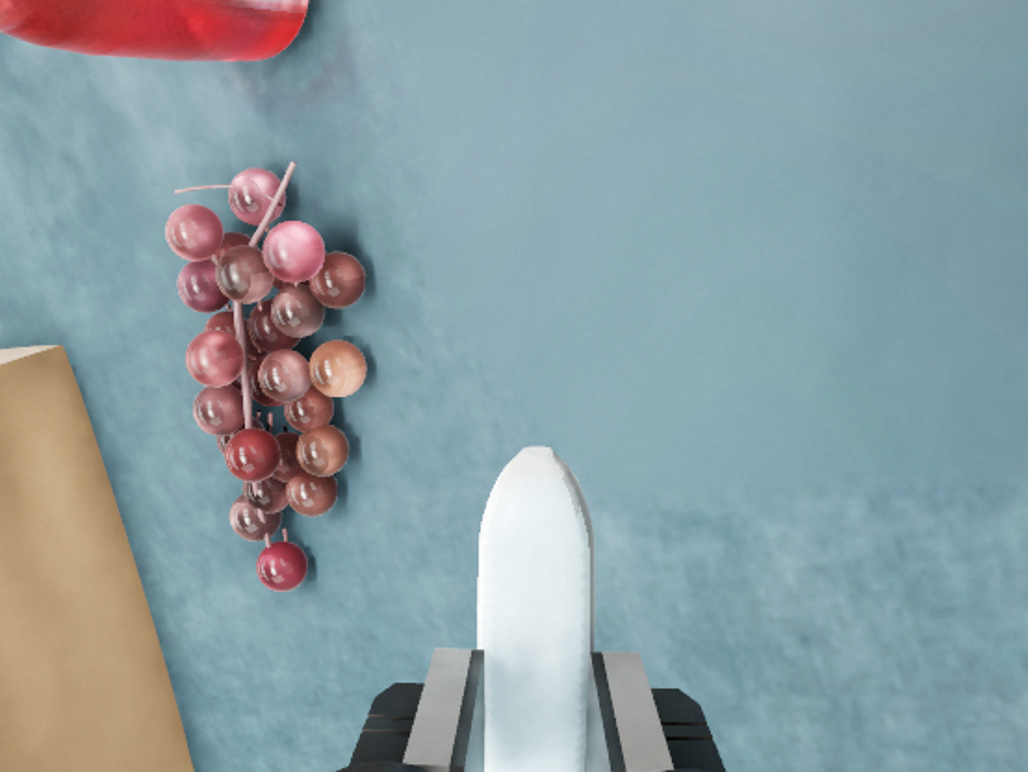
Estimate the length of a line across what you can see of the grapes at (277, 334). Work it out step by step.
Real size ≈ 12.7 cm
Opposite edges: (252, 169), (305, 515)
Size in the image = √((305 − 252)² + (515 − 169)²) = 350 px
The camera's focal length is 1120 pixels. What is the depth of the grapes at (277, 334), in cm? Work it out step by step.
Distance = focal length × real size / size in the image = 1120 × 12.7 / 350 = 40.6 cm
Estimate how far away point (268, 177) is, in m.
0.392
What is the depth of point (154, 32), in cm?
32.5
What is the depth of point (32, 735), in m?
0.447
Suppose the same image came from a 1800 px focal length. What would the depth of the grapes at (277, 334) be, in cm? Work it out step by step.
Distance = focal length × real size / size in the image = 1800 × 12.7 / 350 = 65.3 cm
